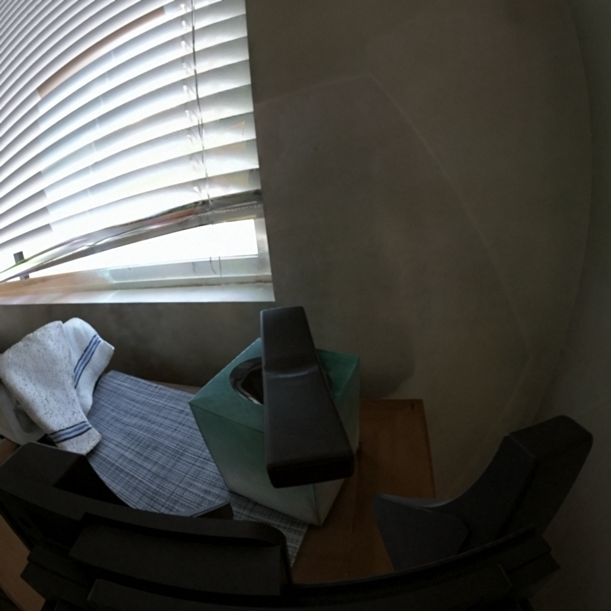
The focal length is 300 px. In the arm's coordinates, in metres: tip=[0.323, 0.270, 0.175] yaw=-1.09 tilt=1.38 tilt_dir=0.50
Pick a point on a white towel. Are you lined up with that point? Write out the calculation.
White towel: pixel (53, 385)
Where the gripper would land if lowered straight down: (317, 573)
Offset right in the image ≈ -0.372 m
Offset up in the image ≈ 0.196 m
Image right, in the arm's axes = (cos(yaw), sin(yaw)) = (cos(-1.09), sin(-1.09)) = (0.462, -0.887)
Image up, in the arm's axes = (-sin(yaw), cos(yaw)) = (0.887, 0.462)
Move = offset right × image right + offset up × image up = -0.372 × (0.462, -0.887) + 0.196 × (0.887, 0.462) = (0.002, 0.421) m
Goal = tip + move = (0.323, 0.270) + (0.002, 0.421) = (0.325, 0.691) m
Length of the move = √(0.002² + 0.421²) = 0.421 m
Lined up (within 0.02 m)? 0.421 ≥ 0.02, so no
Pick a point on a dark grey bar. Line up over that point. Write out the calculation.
Dark grey bar: pixel (297, 405)
Where the gripper would land if lowered straight down: (317, 573)
Offset right in the image ≈ 0.002 m
Offset up in the image ≈ 0.063 m
Image right, in the arm's axes = (cos(yaw), sin(yaw)) = (cos(-1.09), sin(-1.09)) = (0.462, -0.887)
Image up, in the arm's axes = (-sin(yaw), cos(yaw)) = (0.887, 0.462)
Move = offset right × image right + offset up × image up = 0.002 × (0.462, -0.887) + 0.063 × (0.887, 0.462) = (0.057, 0.027) m
Goal = tip + move = (0.323, 0.270) + (0.057, 0.027) = (0.380, 0.297) m
Length of the move = √(0.057² + 0.027²) = 0.063 m
Lined up before moving (within 0.02 m)? 0.063 ≥ 0.02, so no
